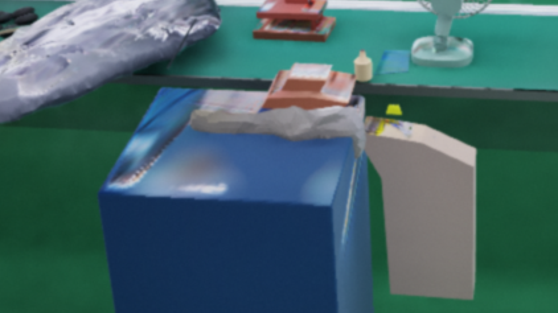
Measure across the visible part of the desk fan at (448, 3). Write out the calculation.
True size ≈ 19.4 cm
Endpoints: (419, 3), (490, 3)
Apparent size = 490 - 419 = 71 px
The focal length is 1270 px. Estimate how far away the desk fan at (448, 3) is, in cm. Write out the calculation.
Distance from the camera = focal length · true size / apparent size = 1270 · 19.4 / 71 = 347.0 cm
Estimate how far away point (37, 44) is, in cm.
333.8
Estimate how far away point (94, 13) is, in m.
3.470
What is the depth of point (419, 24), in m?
3.596
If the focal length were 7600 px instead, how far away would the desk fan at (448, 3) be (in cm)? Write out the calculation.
Distance from the camera = focal length · true size / apparent size = 7600 · 19.4 / 71 = 2076.6 cm
